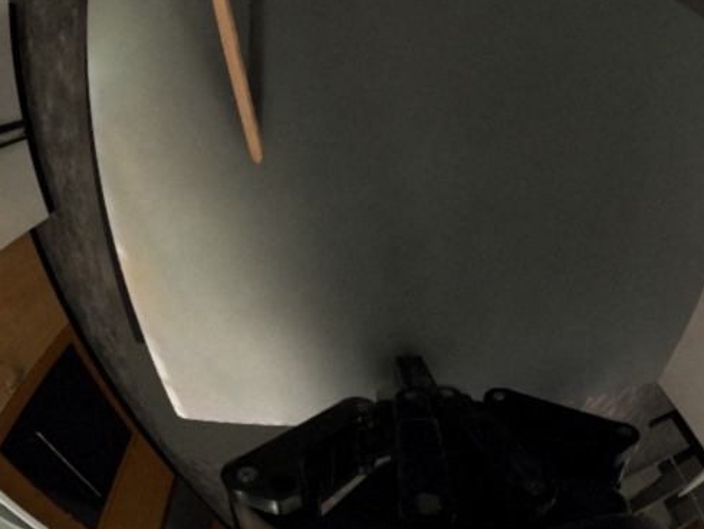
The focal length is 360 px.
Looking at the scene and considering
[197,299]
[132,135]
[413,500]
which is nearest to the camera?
[413,500]

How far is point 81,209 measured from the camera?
3.484ft

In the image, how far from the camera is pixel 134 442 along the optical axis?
1454 mm

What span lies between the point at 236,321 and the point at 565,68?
0.17 m

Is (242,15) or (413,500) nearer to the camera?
(413,500)

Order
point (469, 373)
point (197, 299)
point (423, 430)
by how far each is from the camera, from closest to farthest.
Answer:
point (423, 430) → point (197, 299) → point (469, 373)

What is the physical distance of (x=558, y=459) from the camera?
0.325ft

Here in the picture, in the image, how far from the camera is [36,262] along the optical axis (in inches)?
39.81

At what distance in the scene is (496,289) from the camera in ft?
0.49

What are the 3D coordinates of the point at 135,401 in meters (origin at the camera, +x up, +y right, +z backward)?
(-0.723, -1.151, -1.571)

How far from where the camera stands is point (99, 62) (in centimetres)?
9.9

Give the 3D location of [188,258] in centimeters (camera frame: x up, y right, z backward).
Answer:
(0.3, -6.7, -13.8)

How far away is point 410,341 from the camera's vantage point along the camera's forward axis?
0.16 m

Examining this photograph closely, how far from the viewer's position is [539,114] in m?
0.12

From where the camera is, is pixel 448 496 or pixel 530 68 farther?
pixel 530 68

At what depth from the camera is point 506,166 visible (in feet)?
0.41

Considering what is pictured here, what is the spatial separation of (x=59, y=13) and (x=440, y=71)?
1417mm

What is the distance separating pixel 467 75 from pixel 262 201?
0.09 metres

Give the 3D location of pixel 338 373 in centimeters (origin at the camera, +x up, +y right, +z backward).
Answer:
(-5.2, -0.7, -16.8)

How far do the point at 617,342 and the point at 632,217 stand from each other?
8.2 cm

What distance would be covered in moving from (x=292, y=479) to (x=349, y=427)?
1.21 inches
